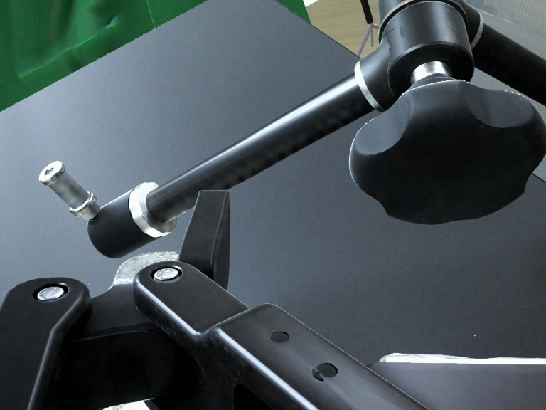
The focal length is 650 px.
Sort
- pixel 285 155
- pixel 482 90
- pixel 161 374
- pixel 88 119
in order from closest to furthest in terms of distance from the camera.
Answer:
pixel 161 374
pixel 482 90
pixel 285 155
pixel 88 119

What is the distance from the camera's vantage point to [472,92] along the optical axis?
0.743 ft

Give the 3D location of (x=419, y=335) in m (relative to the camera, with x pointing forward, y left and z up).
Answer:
(0.442, -0.100, -0.089)

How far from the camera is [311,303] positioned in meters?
0.49

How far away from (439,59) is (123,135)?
1.893ft

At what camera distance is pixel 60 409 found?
10.8cm

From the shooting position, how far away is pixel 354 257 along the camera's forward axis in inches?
20.26

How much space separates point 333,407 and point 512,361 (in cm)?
3.5

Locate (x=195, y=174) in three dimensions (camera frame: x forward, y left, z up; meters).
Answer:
(0.343, 0.041, 0.016)

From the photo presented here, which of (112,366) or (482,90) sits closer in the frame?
(112,366)

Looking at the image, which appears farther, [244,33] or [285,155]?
[244,33]

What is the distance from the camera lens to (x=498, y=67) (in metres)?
0.32

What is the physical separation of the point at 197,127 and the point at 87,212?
0.38 m

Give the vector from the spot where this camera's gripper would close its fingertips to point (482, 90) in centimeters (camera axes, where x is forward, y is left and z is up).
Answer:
(6.1, -4.2, 4.1)

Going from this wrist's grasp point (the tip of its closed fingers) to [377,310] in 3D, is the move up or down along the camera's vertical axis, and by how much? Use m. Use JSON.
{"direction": "down", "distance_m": 0.076}

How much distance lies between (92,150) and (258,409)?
731mm

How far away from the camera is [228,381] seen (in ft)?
0.30

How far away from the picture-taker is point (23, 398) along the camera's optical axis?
8.4 centimetres

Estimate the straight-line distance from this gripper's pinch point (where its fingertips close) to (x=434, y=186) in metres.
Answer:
0.08

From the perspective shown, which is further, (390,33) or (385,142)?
(390,33)

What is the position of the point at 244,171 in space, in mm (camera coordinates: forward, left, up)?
(331, 15, 17)

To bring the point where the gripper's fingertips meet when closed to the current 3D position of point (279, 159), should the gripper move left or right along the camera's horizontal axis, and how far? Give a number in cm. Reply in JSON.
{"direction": "left", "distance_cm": 2.9}

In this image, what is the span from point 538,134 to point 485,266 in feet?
0.83

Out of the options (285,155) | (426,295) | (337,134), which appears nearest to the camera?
(285,155)

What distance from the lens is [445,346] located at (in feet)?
1.41

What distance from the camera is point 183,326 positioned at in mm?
99

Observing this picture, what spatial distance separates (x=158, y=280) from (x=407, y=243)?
1.363ft
